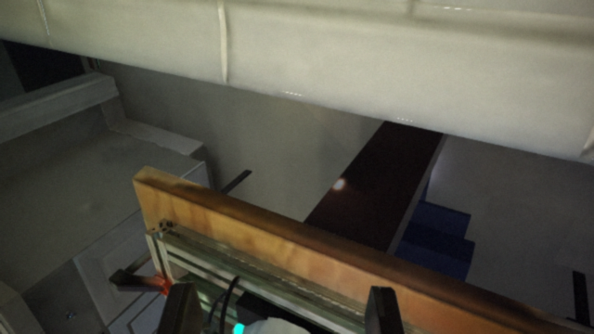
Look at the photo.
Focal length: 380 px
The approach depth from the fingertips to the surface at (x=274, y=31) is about 10.6 centimetres.
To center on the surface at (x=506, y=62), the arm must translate right.
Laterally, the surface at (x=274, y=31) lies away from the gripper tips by 0.6 centimetres to the left.
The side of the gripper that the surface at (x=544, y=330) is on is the right.
